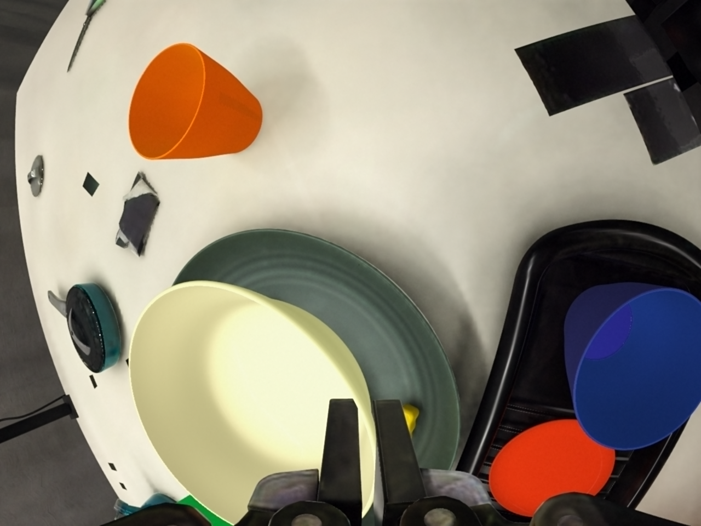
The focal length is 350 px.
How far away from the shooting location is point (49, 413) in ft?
1.38

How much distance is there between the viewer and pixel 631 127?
15.6 centimetres

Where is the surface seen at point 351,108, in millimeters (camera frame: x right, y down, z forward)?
(1, -105, 219)

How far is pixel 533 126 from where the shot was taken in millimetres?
180

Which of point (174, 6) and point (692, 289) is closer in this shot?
point (692, 289)

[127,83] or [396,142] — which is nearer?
[396,142]

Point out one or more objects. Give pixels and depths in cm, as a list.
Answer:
- dark cloth scrap (139,204): 30.0 cm
- grey lid (33,177): 40.4 cm
- blue cup (629,375): 14.8 cm
- cookware (86,339): 32.6 cm
- orange cup (182,79): 21.1 cm

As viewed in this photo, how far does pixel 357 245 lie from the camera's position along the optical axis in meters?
0.23

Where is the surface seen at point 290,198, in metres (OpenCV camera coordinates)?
(-0.043, -0.046, 0.243)

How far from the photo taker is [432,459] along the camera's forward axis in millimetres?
207

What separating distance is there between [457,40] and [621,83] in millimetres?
113

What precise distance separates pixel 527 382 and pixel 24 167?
2.780 feet

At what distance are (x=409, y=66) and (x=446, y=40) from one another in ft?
0.10

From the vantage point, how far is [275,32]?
0.23 m

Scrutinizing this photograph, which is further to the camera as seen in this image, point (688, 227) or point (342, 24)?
point (342, 24)

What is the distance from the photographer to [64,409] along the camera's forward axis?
1.484ft

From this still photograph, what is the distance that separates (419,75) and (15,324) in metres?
1.16

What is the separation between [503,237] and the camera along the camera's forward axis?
0.643 feet
